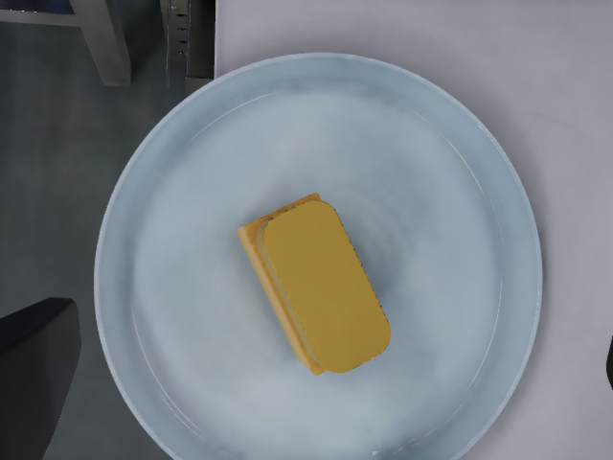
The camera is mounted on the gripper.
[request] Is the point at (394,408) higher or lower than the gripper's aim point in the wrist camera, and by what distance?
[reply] 12.3 centimeters down.
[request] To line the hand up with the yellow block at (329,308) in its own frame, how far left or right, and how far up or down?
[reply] 0.1 centimeters right / 5.2 centimeters down.
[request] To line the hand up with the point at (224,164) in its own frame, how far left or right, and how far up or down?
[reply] 4.1 centimeters left / 2.2 centimeters down.
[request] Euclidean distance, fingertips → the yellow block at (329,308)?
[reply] 11.9 centimeters.
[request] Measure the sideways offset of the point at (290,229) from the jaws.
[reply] 1.2 centimeters left.
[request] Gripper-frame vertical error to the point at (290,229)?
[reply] 2.7 centimeters down.
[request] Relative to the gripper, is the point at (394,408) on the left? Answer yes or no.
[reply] No.
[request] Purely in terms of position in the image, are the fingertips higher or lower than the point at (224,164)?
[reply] Lower.
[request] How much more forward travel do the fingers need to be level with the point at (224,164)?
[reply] 17.7 centimeters.
